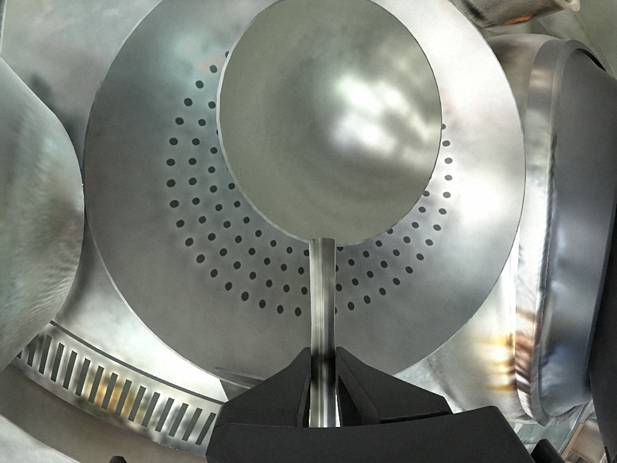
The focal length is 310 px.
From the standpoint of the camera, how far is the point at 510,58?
22.0cm

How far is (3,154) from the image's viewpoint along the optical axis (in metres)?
0.072

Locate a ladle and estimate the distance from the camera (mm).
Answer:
(314, 173), 174 mm

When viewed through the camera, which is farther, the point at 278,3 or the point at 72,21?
the point at 72,21

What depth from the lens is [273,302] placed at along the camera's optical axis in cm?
19.9

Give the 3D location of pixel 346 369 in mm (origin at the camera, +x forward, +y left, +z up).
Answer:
(101, -14, -49)

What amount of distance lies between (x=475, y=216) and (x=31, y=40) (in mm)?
390

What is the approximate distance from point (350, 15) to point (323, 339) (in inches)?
6.45

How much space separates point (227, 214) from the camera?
20.0 centimetres

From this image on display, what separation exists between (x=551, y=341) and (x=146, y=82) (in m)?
0.341

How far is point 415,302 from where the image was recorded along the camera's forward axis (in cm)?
20.2

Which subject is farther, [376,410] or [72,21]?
[72,21]

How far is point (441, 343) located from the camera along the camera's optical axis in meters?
0.178

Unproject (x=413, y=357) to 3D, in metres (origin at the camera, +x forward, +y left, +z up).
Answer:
(0.180, -0.069, -0.082)

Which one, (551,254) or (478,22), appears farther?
(478,22)

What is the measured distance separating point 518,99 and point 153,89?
27.1 cm

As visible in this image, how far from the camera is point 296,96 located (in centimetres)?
16.1

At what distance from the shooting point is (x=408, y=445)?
52mm
